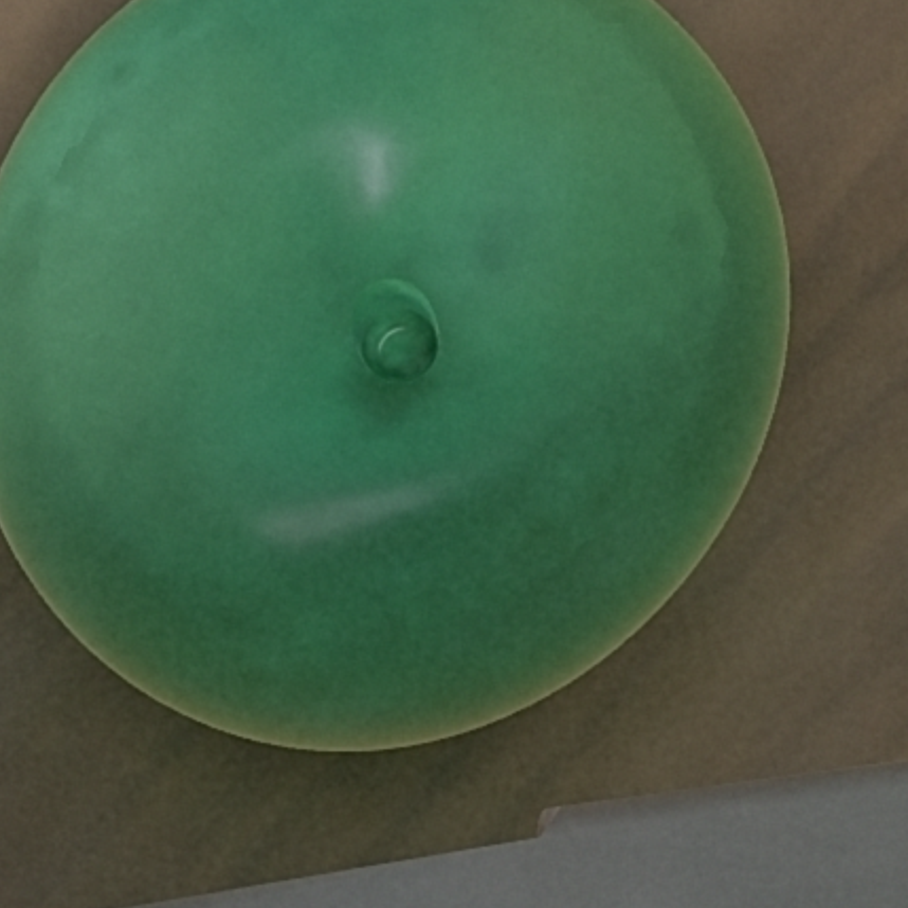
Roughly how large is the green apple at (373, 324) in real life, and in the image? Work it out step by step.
Physical span ≈ 7.2 cm
Opposite edges: (69, 628), (677, 21)
Apparent span = √((677 − 69)² + (628 − 21)²) = 859 px
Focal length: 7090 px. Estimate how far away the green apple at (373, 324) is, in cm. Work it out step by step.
Distance from the camera = focal length × physical span / apparent span = 7090 × 7.2 / 859 = 59.4 cm
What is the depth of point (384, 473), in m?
0.579
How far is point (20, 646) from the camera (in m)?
0.648
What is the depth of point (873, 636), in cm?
65.1
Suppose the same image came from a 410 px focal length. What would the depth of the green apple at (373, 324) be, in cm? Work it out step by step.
Distance from the camera = focal length × physical span / apparent span = 410 × 7.2 / 859 = 3.4 cm
